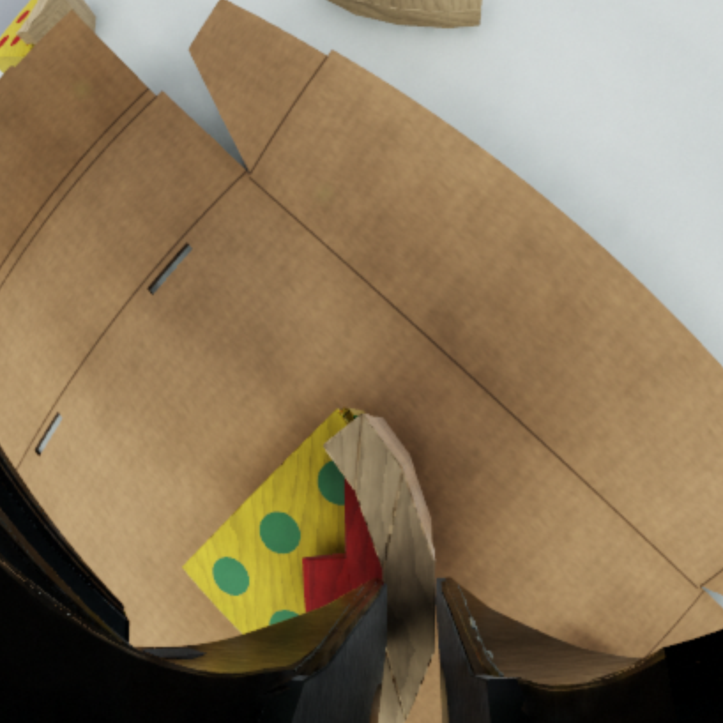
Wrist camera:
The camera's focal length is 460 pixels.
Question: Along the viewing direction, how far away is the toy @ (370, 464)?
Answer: 10.4 centimetres.

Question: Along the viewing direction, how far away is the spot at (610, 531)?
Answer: 13.7 centimetres.

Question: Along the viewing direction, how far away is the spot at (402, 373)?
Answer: 15.6 centimetres.

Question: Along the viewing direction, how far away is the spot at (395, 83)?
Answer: 17.6 centimetres.

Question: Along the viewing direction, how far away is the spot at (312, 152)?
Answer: 16.2 centimetres.

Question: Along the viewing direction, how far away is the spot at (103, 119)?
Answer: 16.6 centimetres.

